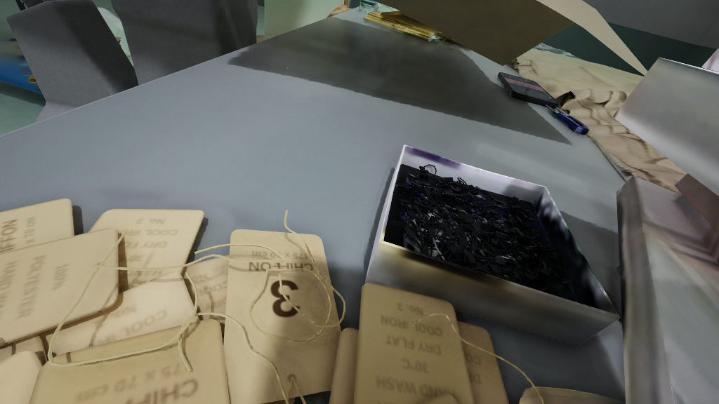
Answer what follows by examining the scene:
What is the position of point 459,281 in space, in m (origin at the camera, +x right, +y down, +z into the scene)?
(0.042, 0.033, 0.117)

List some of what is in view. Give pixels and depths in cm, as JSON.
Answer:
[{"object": "white box", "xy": [427, 271], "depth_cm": 11.7}]

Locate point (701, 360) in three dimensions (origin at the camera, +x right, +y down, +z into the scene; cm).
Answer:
(8.9, 4.1, 7.3)

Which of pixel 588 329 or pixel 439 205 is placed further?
pixel 439 205

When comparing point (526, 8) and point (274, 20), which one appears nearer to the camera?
point (526, 8)

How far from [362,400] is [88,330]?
8.8 cm

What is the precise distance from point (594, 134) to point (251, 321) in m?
0.479

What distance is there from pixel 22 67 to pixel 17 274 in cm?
196.3

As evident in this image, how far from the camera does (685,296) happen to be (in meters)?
0.092

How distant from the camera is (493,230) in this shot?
0.496ft

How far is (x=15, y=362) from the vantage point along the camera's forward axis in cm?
7.4

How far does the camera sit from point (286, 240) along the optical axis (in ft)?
0.422

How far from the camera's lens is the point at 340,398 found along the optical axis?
3.45 inches

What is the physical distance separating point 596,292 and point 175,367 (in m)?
0.162

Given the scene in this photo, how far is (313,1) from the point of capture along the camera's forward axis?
1.154 m

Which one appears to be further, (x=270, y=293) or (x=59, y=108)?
(x=59, y=108)

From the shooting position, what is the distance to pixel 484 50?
1.636 ft

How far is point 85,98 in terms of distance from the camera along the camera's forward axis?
0.553m
